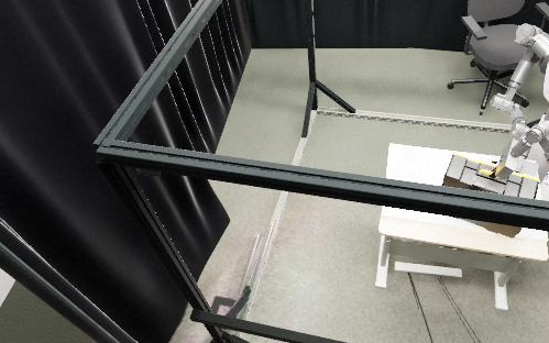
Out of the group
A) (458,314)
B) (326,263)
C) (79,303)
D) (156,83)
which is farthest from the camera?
(326,263)

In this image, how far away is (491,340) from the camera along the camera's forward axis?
251.8 cm

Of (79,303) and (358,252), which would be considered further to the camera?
(358,252)

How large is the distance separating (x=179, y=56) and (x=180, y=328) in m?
1.890

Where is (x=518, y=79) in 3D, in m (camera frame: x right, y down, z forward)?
(1.350, -0.508, 2.388)

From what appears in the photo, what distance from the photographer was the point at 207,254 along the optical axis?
9.760 feet

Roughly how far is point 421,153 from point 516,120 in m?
0.518

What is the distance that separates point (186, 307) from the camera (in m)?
2.837

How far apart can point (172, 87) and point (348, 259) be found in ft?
5.116

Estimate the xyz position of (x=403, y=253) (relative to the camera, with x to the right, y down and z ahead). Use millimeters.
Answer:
(759, 479, 2641)

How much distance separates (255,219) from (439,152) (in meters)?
1.324

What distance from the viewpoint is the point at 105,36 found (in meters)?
1.648

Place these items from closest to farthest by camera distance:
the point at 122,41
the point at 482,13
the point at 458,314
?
the point at 122,41
the point at 458,314
the point at 482,13

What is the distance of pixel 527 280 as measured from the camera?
8.815 ft

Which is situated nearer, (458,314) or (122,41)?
(122,41)

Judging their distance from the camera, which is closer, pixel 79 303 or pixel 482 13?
pixel 79 303

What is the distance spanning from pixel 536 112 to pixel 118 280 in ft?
10.676

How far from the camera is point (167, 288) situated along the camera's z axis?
260.9 cm

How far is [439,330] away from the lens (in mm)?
2582

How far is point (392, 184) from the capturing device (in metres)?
1.004

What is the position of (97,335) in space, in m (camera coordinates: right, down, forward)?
(-0.480, 0.444, 1.267)

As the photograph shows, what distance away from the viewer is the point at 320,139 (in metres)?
3.533

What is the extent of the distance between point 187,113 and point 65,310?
6.585ft
